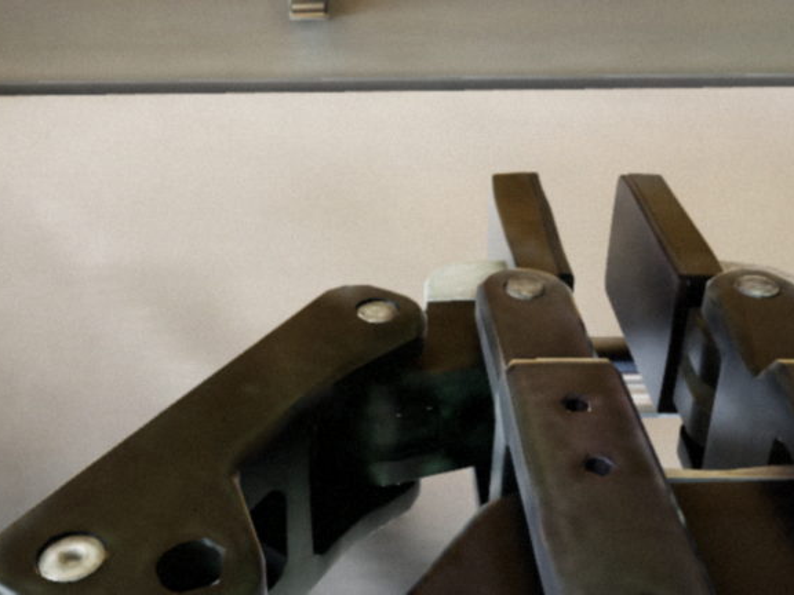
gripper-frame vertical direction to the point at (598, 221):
Down.
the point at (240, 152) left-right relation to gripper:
Left.
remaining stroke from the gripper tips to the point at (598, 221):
6.3 centimeters.
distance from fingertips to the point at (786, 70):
13.9 centimeters.
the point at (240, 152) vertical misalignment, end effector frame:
Down: 2.0 centimeters.
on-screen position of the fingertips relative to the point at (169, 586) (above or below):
Above.
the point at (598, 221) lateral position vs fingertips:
Right: 2.0 centimeters.
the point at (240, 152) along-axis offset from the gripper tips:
8.6 centimeters.
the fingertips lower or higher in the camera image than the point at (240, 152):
Lower.
